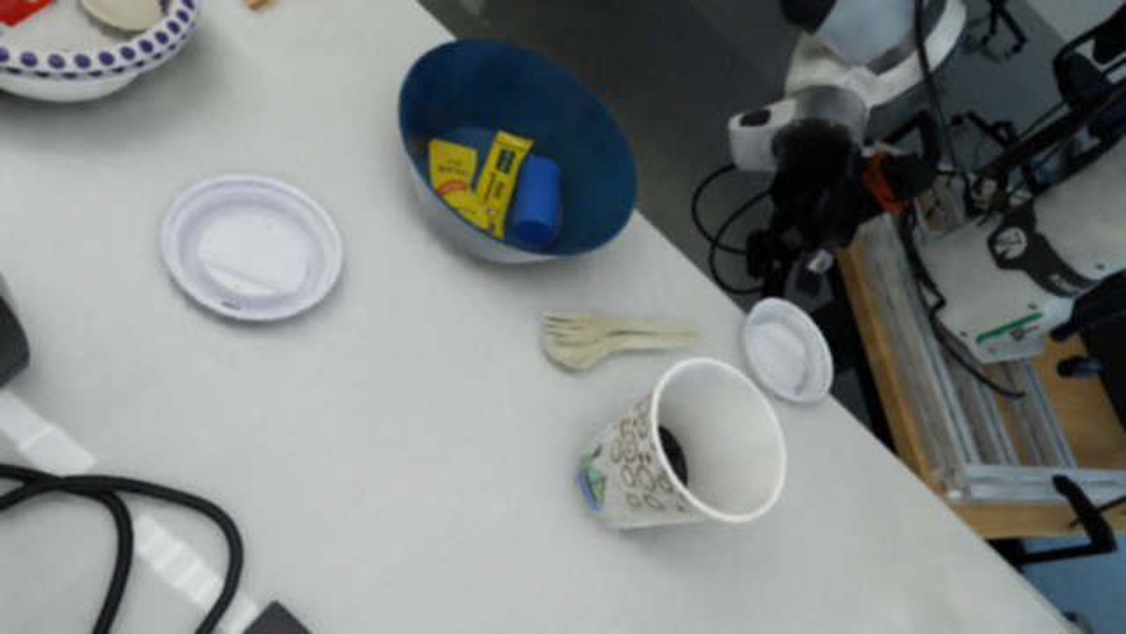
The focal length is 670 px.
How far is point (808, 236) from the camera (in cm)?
58.8
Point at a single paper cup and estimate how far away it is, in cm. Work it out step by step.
Position in the image: (734, 412)
Edges: (585, 446), (782, 437)
Size in the image = sqrt((782 - 585)^2 + (446 - 437)^2) = 197 px
True size ≈ 11.9 cm
Depth = focal length * true size / size in the image = 670 * 11.9 / 197 = 40.5 cm
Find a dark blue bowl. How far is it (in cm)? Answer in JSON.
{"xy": [500, 78], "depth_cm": 49.8}
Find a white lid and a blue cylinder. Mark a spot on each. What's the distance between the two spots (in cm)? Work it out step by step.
White lid: at (780, 342), depth ≈ 57.9 cm
Blue cylinder: at (533, 185), depth ≈ 48.8 cm
Difference across the image ≈ 24.0 cm
Depth difference = 57.9 - 48.8 = 9.1 cm
Distance = sqrt(difference across the image^2 + depth difference^2) = sqrt(24.0^2 + 9.1^2) = 25.7 cm
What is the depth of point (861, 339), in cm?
88.6
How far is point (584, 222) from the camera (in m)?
0.497
